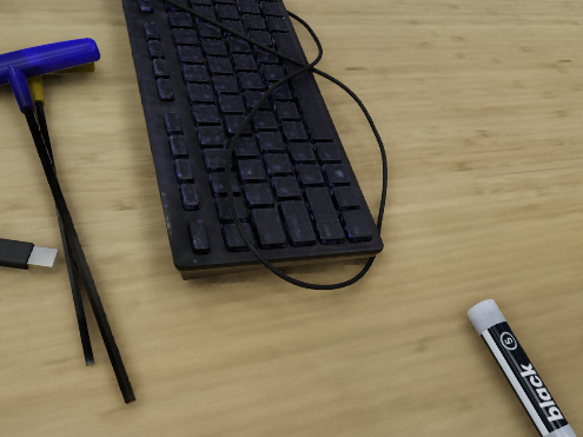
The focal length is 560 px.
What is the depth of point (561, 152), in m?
0.463
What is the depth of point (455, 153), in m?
0.433
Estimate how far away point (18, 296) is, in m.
0.294
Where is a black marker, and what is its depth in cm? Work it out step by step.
Location: (542, 408)
Endpoints: (510, 385), (535, 369)
Size in the image = √((535 − 510)² + (385 − 369)²) = 30 px
Actual size ≈ 1.7 cm
Distance from the camera = focal length × actual size ÷ size in the image = 560 × 1.7 ÷ 30 = 31.7 cm
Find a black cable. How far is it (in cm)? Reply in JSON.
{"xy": [290, 279], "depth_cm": 30.3}
